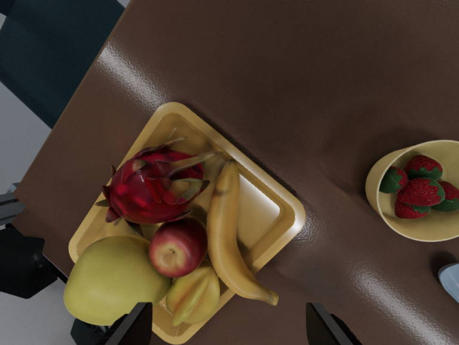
In the gripper's forward direction, the gap from the tips to the red dragon fruit at [138, 190] measures 8.7 cm.
In the gripper's forward direction, the gap from the tips to the red apple at [178, 247] measures 12.3 cm.
In the gripper's forward direction, the gap from the tips to the red strawberry at [412, 195] measures 10.1 cm.
In the gripper's forward direction, the gap from the tips to the yellow banana at [220, 230] measures 13.9 cm.
In the gripper's forward direction, the gap from the tips to the spot at [109, 218] measures 10.9 cm.
In the gripper's forward direction, the gap from the tips to the spot at [278, 166] measures 15.9 cm.
